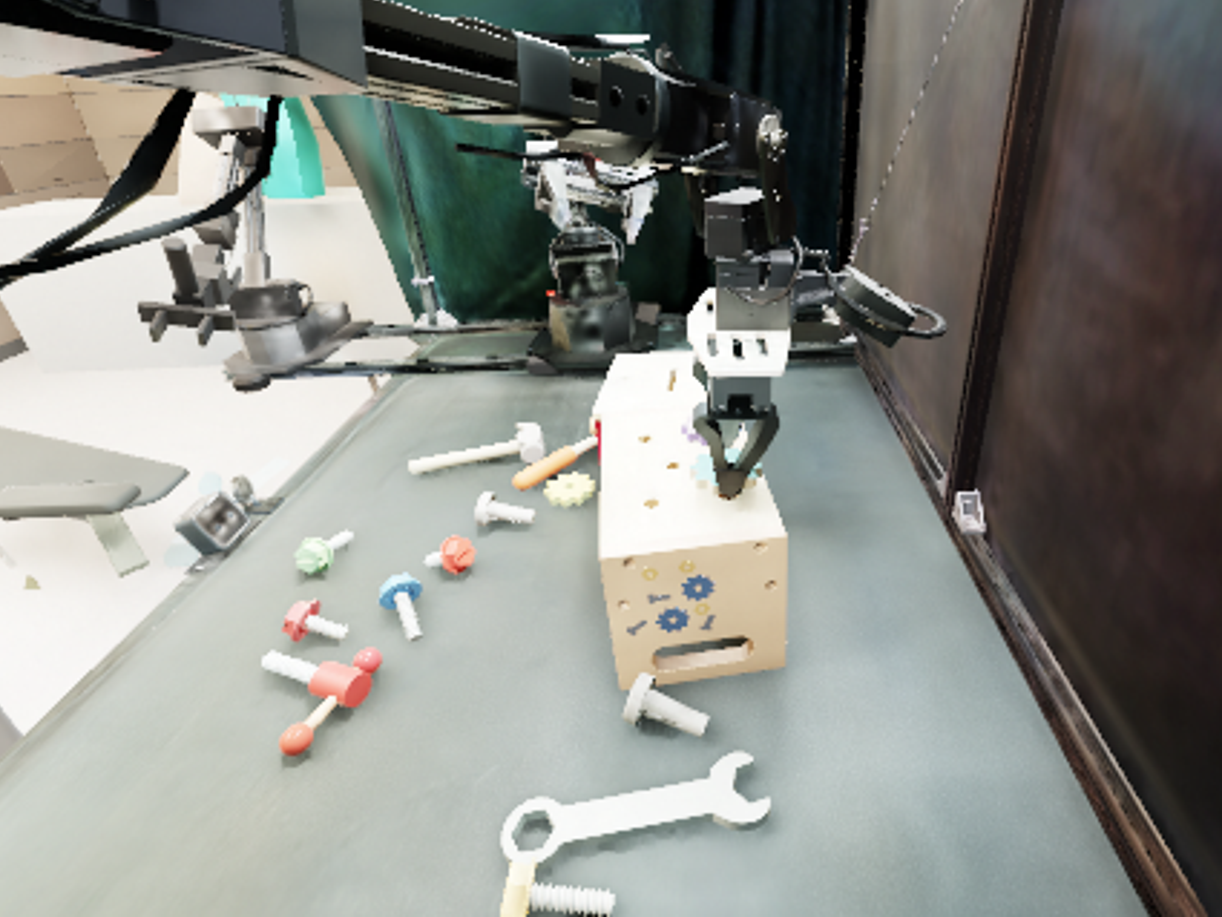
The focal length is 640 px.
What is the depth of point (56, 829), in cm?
40.7
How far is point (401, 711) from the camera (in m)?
0.473
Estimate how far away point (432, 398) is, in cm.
94.4
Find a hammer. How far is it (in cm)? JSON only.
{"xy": [530, 441], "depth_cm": 77.0}
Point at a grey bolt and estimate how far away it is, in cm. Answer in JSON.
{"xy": [642, 691], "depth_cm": 44.0}
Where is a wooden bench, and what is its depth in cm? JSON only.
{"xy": [688, 553], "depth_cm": 43.0}
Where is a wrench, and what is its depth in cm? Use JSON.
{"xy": [671, 809], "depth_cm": 39.2}
